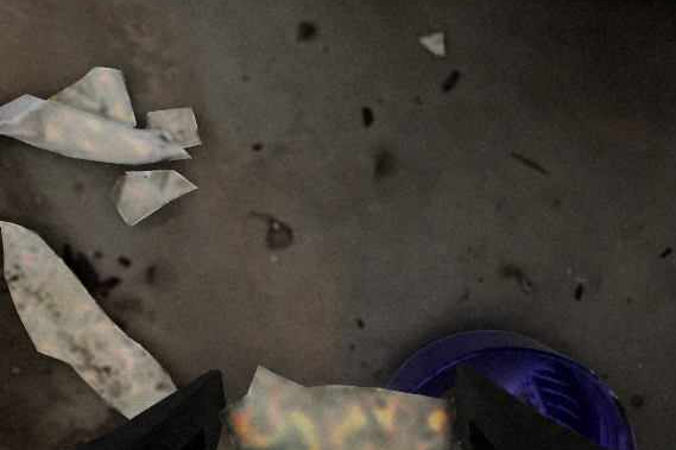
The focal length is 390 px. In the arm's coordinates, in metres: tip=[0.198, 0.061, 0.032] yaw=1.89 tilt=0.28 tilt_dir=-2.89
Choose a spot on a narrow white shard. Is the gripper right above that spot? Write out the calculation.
Narrow white shard: at (36, 114)
Spot straight below the gripper: (342, 320)
Gap right in the image: about -0.117 m
Gap up in the image: about 0.084 m
Image right, in the arm's axes = (cos(yaw), sin(yaw)) = (cos(1.89), sin(1.89)) = (-0.314, 0.949)
Image up, in the arm's axes = (-sin(yaw), cos(yaw)) = (-0.949, -0.314)
Move = gap right * image right + gap up * image up = -0.117 * (-0.314, 0.949) + 0.084 * (-0.949, -0.314) = (-0.043, -0.137) m
Goal = tip + move = (0.198, 0.061) + (-0.043, -0.137) = (0.155, -0.076) m
Length of the move = sqrt((-0.043)^2 + (-0.137)^2) = 0.144 m
Lined up (within 0.02 m)? 0.144 >= 0.02, so no
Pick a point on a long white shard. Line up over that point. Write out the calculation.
Long white shard: at (51, 285)
Spot straight below the gripper: (342, 320)
Gap right in the image: about -0.115 m
Gap up in the image: about 0.018 m
Image right, in the arm's axes = (cos(yaw), sin(yaw)) = (cos(1.89), sin(1.89)) = (-0.314, 0.949)
Image up, in the arm's axes = (-sin(yaw), cos(yaw)) = (-0.949, -0.314)
Move = gap right * image right + gap up * image up = -0.115 * (-0.314, 0.949) + 0.018 * (-0.949, -0.314) = (0.019, -0.115) m
Goal = tip + move = (0.198, 0.061) + (0.019, -0.115) = (0.217, -0.054) m
Length of the move = sqrt(0.019^2 + (-0.115)^2) = 0.117 m
Already lined up (within 0.02 m)? 0.117 >= 0.02, so no
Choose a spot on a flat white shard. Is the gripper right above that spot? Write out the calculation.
Flat white shard: at (144, 189)
Spot straight below the gripper: (342, 320)
Gap right in the image: about -0.080 m
Gap up in the image: about 0.056 m
Image right, in the arm's axes = (cos(yaw), sin(yaw)) = (cos(1.89), sin(1.89)) = (-0.314, 0.949)
Image up, in the arm's axes = (-sin(yaw), cos(yaw)) = (-0.949, -0.314)
Move = gap right * image right + gap up * image up = -0.080 * (-0.314, 0.949) + 0.056 * (-0.949, -0.314) = (-0.028, -0.094) m
Goal = tip + move = (0.198, 0.061) + (-0.028, -0.094) = (0.170, -0.033) m
Length of the move = sqrt((-0.028)^2 + (-0.094)^2) = 0.098 m
Lined up (within 0.02 m)? 0.098 >= 0.02, so no
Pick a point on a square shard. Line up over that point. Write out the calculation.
Square shard: at (181, 118)
Spot straight below the gripper: (342, 320)
Gap right in the image: about -0.065 m
Gap up in the image: about 0.085 m
Image right, in the arm's axes = (cos(yaw), sin(yaw)) = (cos(1.89), sin(1.89)) = (-0.314, 0.949)
Image up, in the arm's axes = (-sin(yaw), cos(yaw)) = (-0.949, -0.314)
Move = gap right * image right + gap up * image up = -0.065 * (-0.314, 0.949) + 0.085 * (-0.949, -0.314) = (-0.060, -0.088) m
Goal = tip + move = (0.198, 0.061) + (-0.060, -0.088) = (0.138, -0.027) m
Length of the move = sqrt((-0.060)^2 + (-0.088)^2) = 0.107 m
Already lined up (within 0.02 m)? 0.107 >= 0.02, so no
